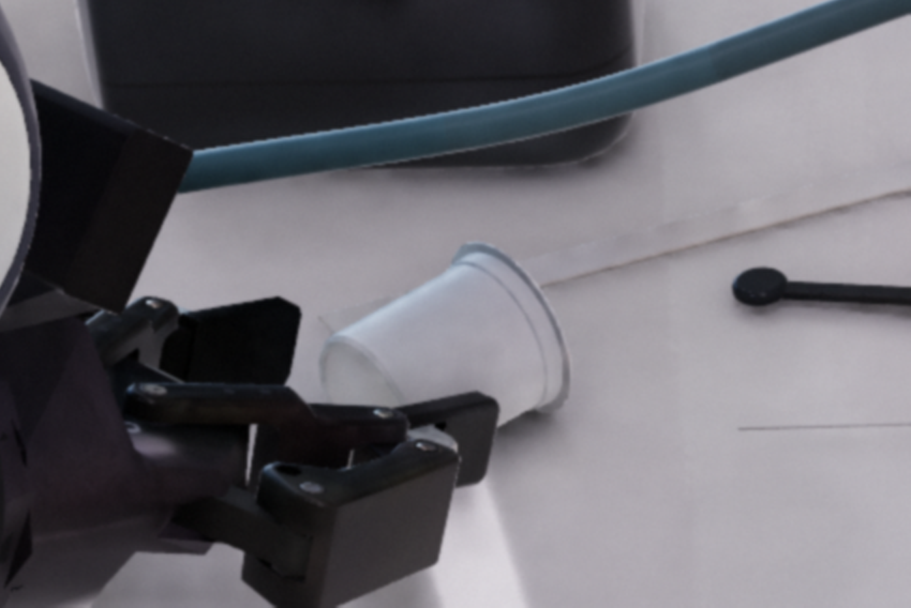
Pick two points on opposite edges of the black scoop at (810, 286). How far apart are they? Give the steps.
Actual size ≈ 4.1 cm
Edge pixels: (731, 286), (897, 286)
Size in the image = 897 - 731 = 166 px
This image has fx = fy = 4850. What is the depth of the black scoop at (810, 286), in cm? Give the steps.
Depth = focal length · actual size / size in the image = 4850 · 4.1 / 166 = 119.8 cm
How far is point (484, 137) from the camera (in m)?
1.040
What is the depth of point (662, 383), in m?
1.181
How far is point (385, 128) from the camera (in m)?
1.049
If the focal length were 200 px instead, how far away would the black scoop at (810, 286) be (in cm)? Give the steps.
Depth = focal length · actual size / size in the image = 200 · 4.1 / 166 = 4.9 cm
